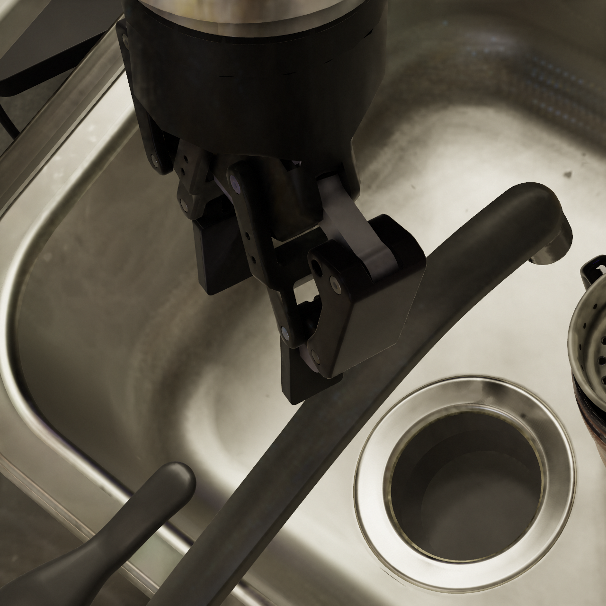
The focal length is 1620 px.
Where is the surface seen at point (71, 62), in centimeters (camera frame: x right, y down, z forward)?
(-15.6, -16.2, 109.6)

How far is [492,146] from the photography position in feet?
3.047

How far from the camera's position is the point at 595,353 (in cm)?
74.3

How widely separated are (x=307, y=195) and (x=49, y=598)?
221mm

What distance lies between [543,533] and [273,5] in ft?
1.583

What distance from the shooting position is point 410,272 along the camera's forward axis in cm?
46.2

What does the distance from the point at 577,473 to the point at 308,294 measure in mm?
191

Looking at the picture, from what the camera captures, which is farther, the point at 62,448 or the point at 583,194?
the point at 583,194

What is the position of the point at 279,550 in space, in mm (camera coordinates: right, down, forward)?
(-12, 131, 856)

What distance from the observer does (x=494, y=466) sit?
89.8cm

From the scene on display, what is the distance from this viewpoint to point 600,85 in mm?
897

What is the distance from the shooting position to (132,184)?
85.0 centimetres

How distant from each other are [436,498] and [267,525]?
28.7 centimetres

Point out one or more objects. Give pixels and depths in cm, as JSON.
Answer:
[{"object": "faucet spout", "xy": [292, 458], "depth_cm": 61.8}, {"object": "tap lever handle", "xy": [48, 588], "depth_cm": 60.6}]

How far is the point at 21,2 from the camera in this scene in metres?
0.811

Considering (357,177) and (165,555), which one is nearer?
(357,177)

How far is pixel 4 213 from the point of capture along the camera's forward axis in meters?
0.829

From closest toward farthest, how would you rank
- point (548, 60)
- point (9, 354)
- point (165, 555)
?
point (165, 555)
point (9, 354)
point (548, 60)
